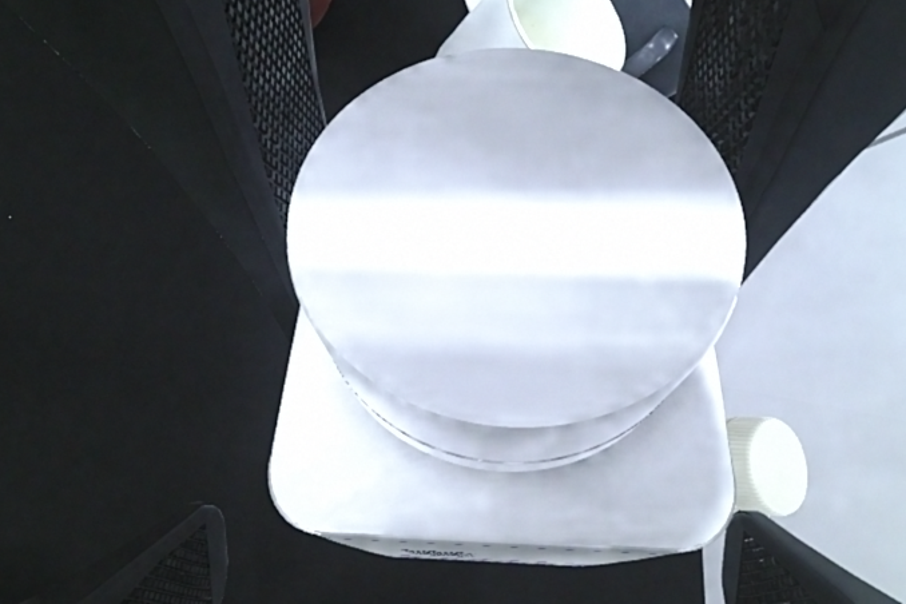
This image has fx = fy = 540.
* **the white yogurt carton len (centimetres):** 5.9
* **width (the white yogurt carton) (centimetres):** 3.4
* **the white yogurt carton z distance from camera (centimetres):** 3.9
